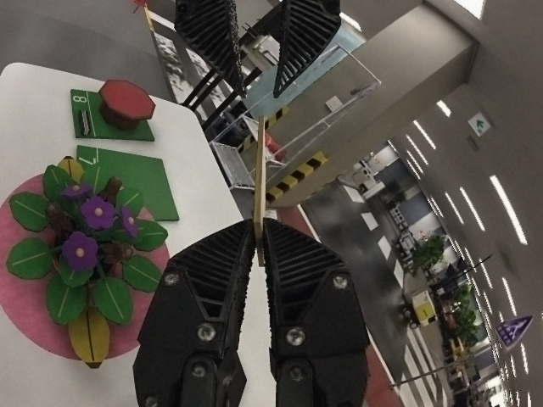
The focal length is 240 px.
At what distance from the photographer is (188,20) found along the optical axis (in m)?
0.083

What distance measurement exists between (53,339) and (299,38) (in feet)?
0.832

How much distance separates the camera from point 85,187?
143 millimetres

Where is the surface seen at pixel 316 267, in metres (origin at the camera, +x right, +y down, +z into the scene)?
(0.015, 0.022, 0.080)

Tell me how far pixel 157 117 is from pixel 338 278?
634mm

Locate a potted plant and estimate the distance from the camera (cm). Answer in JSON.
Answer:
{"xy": [111, 293], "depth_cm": 14.3}

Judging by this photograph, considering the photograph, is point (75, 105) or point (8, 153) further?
point (75, 105)

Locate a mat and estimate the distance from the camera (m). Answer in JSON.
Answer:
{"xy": [81, 99], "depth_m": 0.367}

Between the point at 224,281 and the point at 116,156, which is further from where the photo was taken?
the point at 116,156

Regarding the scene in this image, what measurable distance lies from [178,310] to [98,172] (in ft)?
0.635

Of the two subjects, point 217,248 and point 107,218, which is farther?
point 107,218

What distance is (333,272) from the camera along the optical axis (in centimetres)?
7.7

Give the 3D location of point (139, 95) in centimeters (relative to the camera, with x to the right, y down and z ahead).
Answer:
(-30.2, -24.8, 45.2)

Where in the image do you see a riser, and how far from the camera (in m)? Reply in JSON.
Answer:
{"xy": [120, 97], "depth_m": 0.399}

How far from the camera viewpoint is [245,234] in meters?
0.101

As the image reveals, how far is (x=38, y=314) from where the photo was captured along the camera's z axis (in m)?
0.108

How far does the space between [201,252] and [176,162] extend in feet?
1.614

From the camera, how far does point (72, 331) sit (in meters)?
0.115

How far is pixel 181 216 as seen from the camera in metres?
0.450

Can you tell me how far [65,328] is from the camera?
0.395 feet
